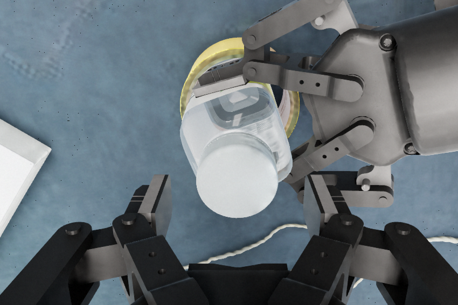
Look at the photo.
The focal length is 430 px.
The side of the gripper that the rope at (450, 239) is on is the right.
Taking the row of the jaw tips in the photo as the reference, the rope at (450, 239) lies below it.
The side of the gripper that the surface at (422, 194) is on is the right.
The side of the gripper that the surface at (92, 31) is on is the left.
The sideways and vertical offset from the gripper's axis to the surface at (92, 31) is 12.0cm to the left and 5.0cm up.
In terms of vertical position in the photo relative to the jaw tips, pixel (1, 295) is further down.
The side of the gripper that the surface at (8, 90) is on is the left.
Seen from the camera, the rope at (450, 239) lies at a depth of 42.9cm.
